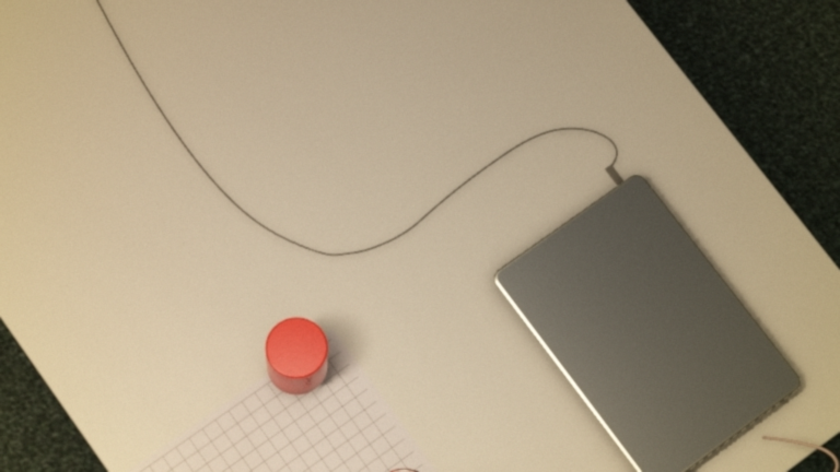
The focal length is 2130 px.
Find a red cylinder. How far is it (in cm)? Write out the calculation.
Location: (290, 356)
Edges: (266, 356), (327, 356)
Size in the image = 327 − 266 = 61 px
Real size ≈ 6.5 cm
Distance = focal length × real size / size in the image = 2130 × 6.5 / 61 = 227.0 cm
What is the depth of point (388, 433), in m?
2.345
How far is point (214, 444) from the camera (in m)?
2.332
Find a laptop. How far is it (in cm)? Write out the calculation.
Location: (607, 331)
Edges: (565, 222), (729, 440)
Size in the image = √((729 − 565)² + (440 − 222)²) = 273 px
Real size ≈ 30.3 cm
Distance = focal length × real size / size in the image = 2130 × 30.3 / 273 = 236.4 cm
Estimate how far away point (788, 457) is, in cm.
236.2
